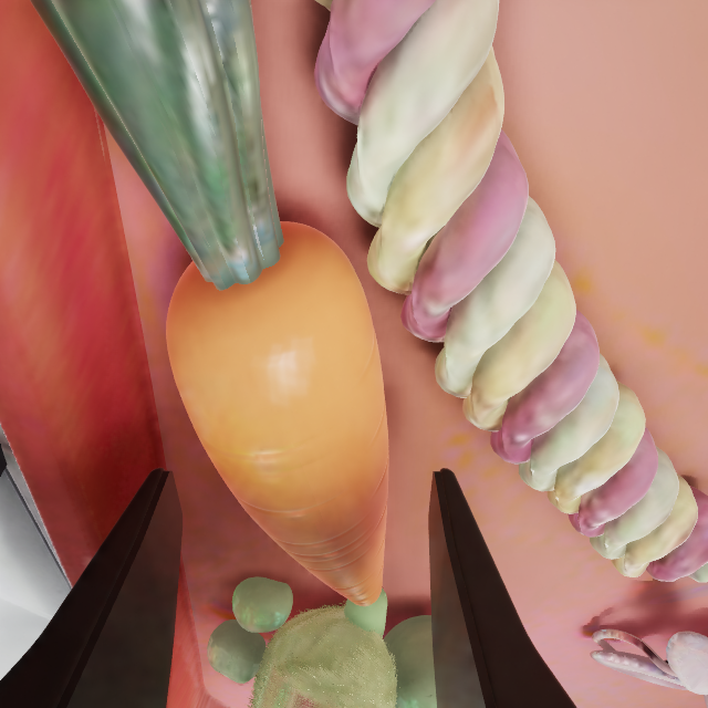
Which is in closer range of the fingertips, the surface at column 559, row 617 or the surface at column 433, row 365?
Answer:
surface at column 433, row 365
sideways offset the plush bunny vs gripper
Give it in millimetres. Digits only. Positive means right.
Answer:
+93
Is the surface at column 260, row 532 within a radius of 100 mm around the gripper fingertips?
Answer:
yes
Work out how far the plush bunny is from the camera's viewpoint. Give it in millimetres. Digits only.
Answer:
143
